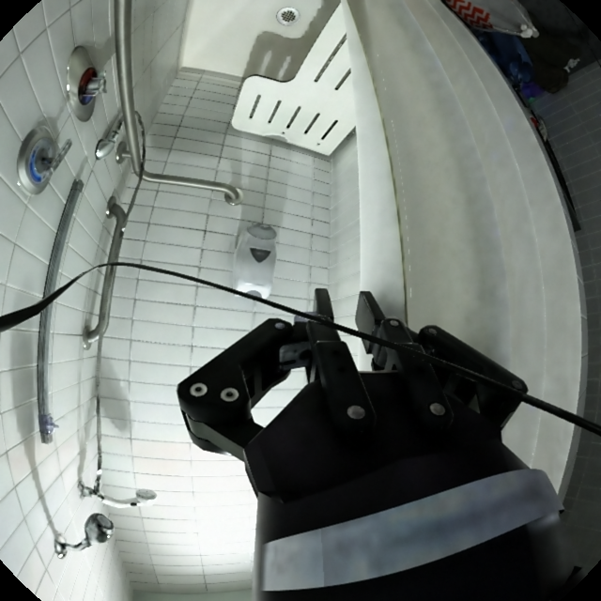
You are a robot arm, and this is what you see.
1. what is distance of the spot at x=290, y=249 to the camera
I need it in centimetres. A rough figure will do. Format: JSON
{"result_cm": 114}
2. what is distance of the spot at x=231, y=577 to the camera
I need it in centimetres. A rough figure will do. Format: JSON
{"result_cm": 79}
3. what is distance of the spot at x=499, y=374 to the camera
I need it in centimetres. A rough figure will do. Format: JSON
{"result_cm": 9}
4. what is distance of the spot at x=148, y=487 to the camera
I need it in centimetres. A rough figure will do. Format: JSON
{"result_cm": 76}
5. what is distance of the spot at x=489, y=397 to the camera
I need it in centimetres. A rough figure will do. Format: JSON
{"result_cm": 8}
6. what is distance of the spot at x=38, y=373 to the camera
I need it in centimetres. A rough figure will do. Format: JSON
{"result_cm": 38}
